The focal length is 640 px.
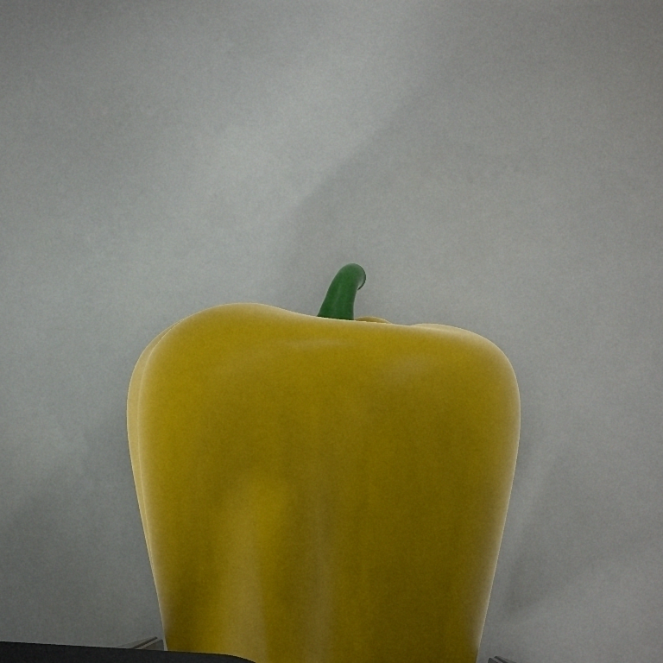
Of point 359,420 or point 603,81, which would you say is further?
point 603,81

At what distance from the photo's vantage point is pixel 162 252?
21.7 centimetres

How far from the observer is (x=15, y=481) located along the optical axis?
19.3 cm

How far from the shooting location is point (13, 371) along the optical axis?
0.206 metres

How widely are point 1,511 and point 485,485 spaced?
148mm

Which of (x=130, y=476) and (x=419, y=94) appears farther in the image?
(x=419, y=94)

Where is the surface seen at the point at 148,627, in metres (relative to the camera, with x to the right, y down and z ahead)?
(-0.050, 0.080, 0.174)

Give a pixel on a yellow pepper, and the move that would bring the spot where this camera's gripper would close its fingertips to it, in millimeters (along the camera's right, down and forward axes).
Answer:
(395, 518), offset (12, -46, -43)

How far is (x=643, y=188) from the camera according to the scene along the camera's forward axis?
0.208 metres

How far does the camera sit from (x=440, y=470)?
10.8 centimetres

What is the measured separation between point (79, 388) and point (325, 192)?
103 millimetres

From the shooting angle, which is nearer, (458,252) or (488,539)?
(488,539)

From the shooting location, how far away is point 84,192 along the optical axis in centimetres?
23.0

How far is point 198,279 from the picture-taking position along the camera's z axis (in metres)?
0.212

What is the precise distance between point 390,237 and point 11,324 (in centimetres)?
12.9

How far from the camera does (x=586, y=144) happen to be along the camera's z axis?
216 millimetres

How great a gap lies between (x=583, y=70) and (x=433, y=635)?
20.0 cm

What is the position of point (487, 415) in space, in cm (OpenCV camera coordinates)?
(2.8, 1.5, 11.5)
